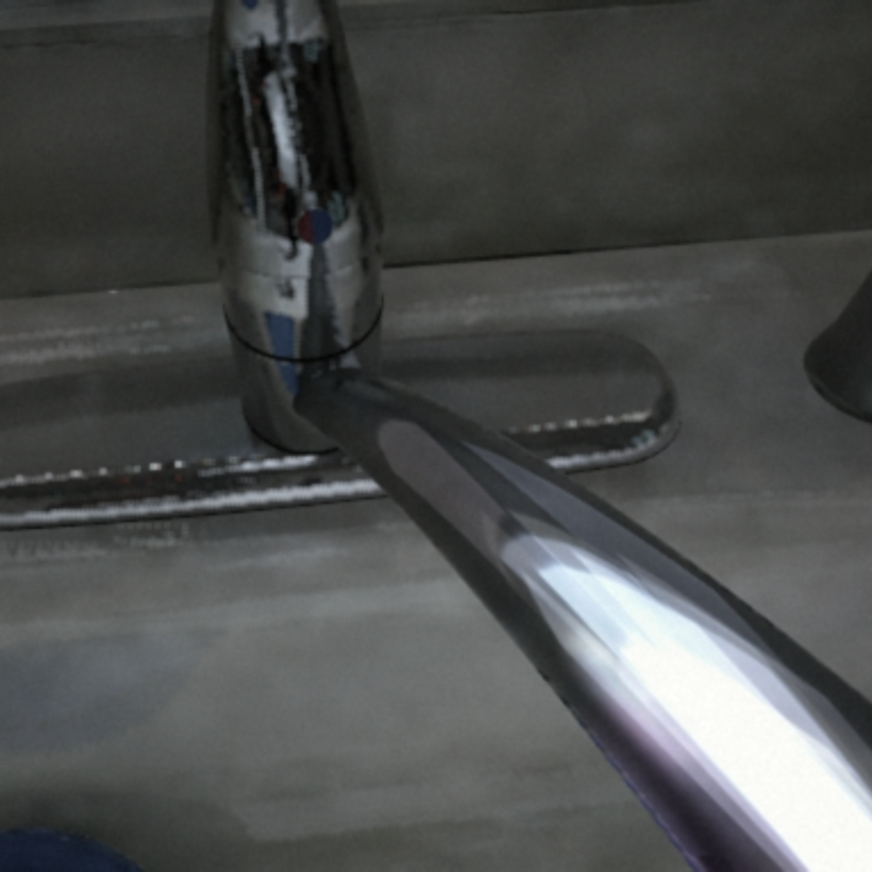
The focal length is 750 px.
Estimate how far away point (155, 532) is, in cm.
24.0
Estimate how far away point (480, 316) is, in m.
0.291
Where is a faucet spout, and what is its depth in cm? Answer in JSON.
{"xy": [711, 689], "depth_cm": 7.9}
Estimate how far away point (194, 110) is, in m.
0.281
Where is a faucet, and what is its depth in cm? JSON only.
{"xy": [305, 112], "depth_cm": 15.8}
